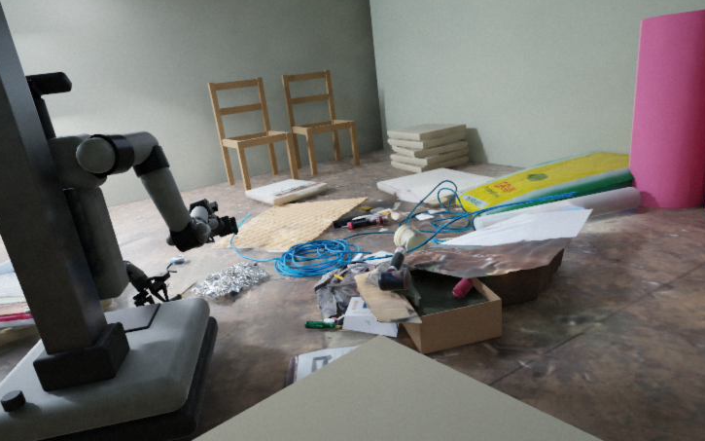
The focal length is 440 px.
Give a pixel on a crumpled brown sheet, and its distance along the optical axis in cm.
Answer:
[530,268], 144.6 cm

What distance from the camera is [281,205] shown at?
308.1 cm

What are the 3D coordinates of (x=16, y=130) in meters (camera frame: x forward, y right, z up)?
(0.855, -0.655, 0.174)

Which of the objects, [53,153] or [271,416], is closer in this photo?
[271,416]

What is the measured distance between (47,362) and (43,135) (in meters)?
0.502

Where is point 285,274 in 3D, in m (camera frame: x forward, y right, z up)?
(1.926, -0.294, -0.235)

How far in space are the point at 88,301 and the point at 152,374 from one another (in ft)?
0.737

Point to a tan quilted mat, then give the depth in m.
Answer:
[265,237], 2.469 m

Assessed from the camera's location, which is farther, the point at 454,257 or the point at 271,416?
the point at 454,257

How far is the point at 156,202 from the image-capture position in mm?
1177

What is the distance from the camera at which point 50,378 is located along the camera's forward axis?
0.992 meters

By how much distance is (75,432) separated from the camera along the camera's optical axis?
0.988m

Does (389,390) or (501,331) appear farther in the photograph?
(501,331)

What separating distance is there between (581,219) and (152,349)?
167.6 cm

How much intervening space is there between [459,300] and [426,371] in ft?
2.951

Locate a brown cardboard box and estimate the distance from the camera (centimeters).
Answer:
(428, 333), 128.2 centimeters

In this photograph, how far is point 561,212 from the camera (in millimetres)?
1956

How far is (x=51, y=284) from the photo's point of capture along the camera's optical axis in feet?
3.115

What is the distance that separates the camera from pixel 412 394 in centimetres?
48.3

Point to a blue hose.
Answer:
[468,228]

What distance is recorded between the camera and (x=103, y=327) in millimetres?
1069
